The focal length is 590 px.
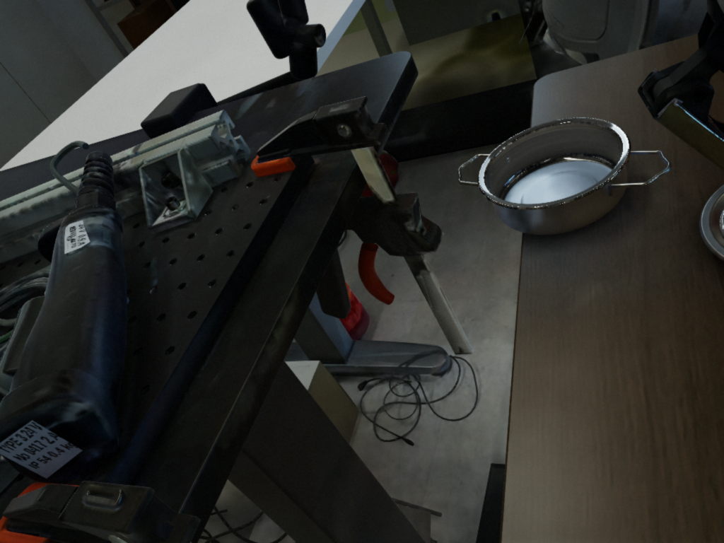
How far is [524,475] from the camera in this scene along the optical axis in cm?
28.0

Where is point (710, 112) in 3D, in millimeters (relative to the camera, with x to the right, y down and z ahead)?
(245, -112, 415)

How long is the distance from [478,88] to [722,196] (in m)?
1.87

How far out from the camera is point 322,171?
423 millimetres

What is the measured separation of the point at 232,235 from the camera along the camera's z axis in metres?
0.38

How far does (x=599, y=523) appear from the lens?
0.25m

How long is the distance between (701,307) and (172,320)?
28.6 cm

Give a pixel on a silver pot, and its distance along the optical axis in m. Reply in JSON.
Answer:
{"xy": [556, 176], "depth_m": 0.431}

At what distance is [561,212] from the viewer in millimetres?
372

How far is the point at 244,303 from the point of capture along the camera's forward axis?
13.49 inches

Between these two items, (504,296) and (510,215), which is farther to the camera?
(504,296)

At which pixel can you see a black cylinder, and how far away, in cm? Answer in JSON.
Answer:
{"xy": [56, 351], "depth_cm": 27.3}

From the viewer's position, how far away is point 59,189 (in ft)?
1.56

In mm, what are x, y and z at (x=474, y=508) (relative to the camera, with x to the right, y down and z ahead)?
(192, 406, 1012)

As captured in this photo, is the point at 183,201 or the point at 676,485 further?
the point at 183,201

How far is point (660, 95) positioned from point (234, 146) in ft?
0.97

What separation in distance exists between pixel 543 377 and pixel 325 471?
230mm

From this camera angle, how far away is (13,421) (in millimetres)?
246
